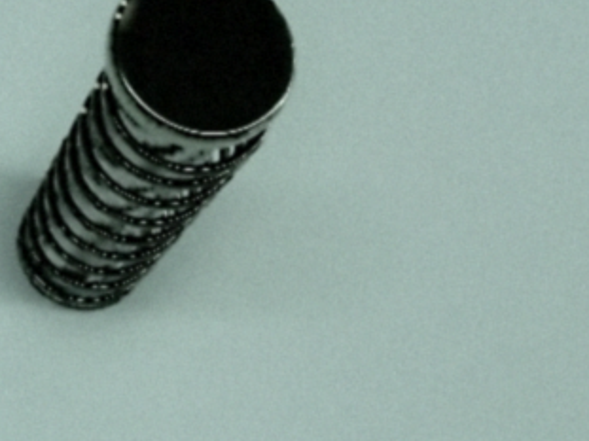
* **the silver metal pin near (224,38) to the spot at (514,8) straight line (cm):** 8.9
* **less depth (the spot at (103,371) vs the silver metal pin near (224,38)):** silver metal pin near (224,38)
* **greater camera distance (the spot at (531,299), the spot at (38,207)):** spot at (531,299)
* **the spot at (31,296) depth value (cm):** 19.1
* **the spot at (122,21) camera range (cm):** 13.9
